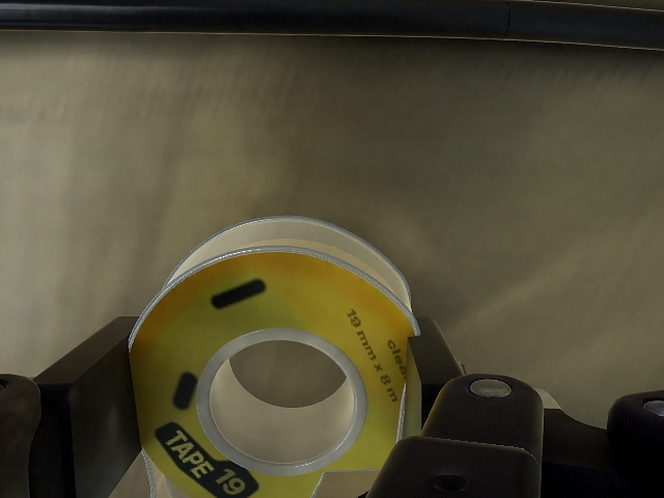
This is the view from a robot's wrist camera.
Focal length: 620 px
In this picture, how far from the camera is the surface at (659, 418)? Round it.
Approx. 0.06 m

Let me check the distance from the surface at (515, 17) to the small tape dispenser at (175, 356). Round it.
Approx. 0.09 m

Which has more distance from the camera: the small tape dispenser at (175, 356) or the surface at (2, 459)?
The small tape dispenser at (175, 356)

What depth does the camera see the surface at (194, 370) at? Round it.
Approx. 0.11 m

